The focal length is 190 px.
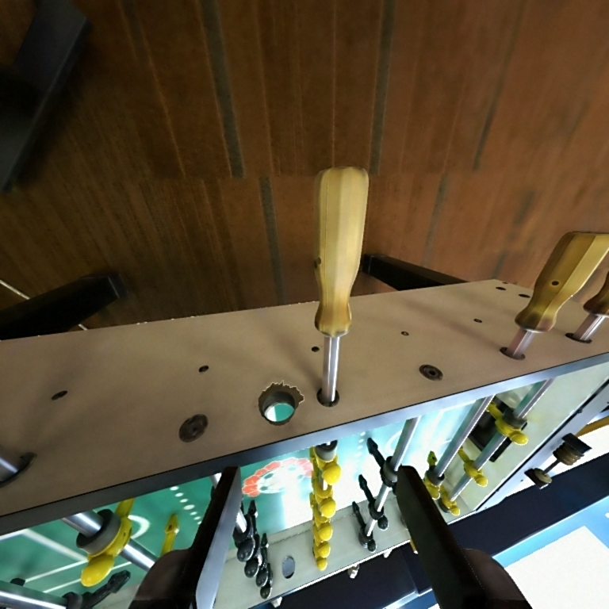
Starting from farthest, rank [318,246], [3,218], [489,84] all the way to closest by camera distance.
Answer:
[489,84], [3,218], [318,246]

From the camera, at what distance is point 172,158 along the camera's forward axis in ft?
2.284

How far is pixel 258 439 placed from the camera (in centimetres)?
18.4

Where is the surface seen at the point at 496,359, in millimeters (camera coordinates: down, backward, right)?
(82, -275, 285)

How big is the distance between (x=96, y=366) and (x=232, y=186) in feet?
2.531

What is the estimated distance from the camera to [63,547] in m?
0.358

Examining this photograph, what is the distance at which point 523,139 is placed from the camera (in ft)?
3.212

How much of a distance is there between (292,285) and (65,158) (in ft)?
3.073

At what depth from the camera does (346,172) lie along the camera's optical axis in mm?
109

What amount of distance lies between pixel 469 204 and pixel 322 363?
1.391 meters

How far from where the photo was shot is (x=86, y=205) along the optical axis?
69.8 centimetres

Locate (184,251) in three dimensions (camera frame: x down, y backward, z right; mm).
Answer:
(-239, -840, -545)

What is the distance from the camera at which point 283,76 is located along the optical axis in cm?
67.0

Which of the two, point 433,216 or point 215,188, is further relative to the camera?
point 433,216

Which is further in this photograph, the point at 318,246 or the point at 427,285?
the point at 427,285

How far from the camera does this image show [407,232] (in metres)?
1.058

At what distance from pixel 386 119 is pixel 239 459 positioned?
120.7cm
